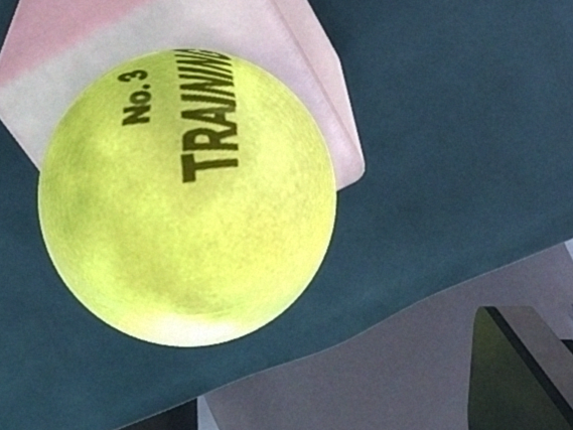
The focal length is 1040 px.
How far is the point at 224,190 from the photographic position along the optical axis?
0.667 feet

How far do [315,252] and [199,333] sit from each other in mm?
30

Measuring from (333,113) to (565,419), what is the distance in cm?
15.5

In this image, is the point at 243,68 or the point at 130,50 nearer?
the point at 243,68

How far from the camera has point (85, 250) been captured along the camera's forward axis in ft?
0.687

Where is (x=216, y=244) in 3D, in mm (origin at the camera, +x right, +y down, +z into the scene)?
(-14, 6, 204)

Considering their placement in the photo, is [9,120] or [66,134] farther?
[9,120]

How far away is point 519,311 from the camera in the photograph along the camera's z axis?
14.4cm

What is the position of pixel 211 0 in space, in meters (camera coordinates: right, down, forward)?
(-0.017, -0.050, 0.240)

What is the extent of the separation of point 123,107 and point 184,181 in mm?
21

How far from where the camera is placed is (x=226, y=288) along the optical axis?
20.9 cm

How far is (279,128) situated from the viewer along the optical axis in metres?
0.213

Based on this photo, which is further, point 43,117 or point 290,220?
point 43,117

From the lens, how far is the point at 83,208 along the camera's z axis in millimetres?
207

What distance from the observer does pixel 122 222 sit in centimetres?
20.4

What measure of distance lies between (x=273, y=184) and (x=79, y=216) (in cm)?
4.0

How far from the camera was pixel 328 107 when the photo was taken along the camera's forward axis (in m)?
0.260
